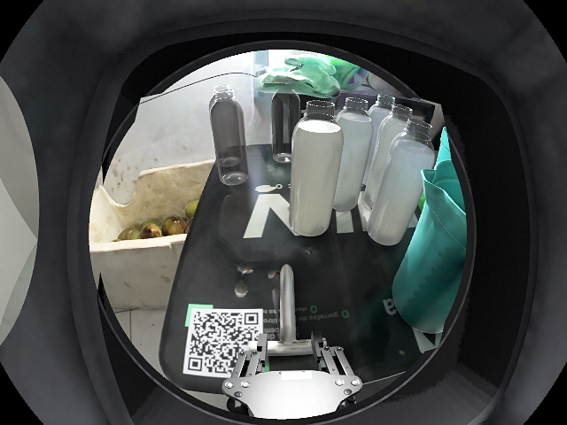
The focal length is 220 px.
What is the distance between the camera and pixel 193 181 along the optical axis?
3.226ft

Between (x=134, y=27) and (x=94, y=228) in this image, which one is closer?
(x=134, y=27)

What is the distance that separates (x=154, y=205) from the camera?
102.6 centimetres

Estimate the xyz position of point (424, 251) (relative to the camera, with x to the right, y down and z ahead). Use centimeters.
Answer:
(14.0, 3.8, 18.5)

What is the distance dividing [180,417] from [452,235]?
196 mm

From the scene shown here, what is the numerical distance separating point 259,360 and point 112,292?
970 millimetres

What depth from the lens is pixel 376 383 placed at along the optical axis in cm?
45.0

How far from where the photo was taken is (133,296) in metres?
0.756

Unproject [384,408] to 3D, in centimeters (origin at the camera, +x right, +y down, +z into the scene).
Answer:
(0.7, 1.4, 1.0)

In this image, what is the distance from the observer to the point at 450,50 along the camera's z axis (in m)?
0.013

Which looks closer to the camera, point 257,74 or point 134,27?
point 134,27

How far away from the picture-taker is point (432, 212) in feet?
0.558

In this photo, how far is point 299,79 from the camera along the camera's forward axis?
0.400 meters

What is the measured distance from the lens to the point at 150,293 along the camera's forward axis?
75.5 cm

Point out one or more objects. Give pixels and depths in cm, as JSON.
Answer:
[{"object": "green plastic bag", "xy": [296, 73], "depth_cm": 42.7}, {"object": "filled clear bottle", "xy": [309, 173], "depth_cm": 27.7}]

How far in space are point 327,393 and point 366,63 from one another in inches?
5.94

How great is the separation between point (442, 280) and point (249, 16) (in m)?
0.228

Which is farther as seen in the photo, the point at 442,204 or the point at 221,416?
the point at 442,204
